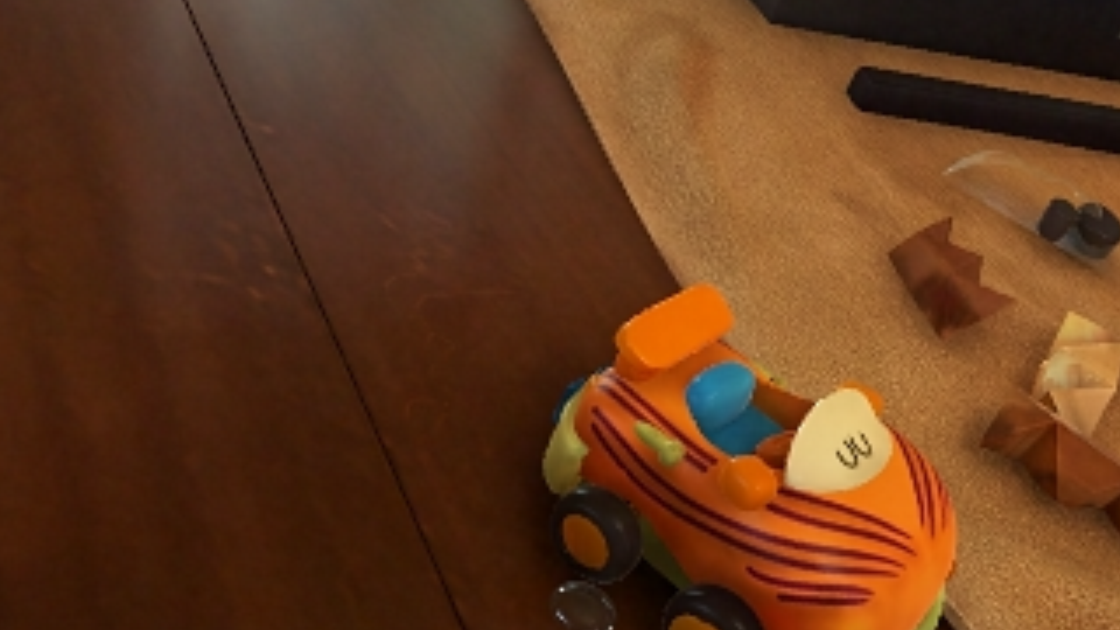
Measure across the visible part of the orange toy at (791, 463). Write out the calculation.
Real size ≈ 8.3 cm
Opposite edges: (665, 607), (860, 385)
Size in the image = √((860 - 665)² + (607 - 385)²) = 295 px
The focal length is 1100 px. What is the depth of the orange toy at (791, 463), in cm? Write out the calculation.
Depth = focal length × real size / size in the image = 1100 × 8.3 / 295 = 30.9 cm
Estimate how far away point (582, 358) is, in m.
0.408
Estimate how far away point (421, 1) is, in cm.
60.2
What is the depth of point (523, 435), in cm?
37.1
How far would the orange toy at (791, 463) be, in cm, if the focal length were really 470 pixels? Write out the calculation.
Depth = focal length × real size / size in the image = 470 × 8.3 / 295 = 13.2 cm
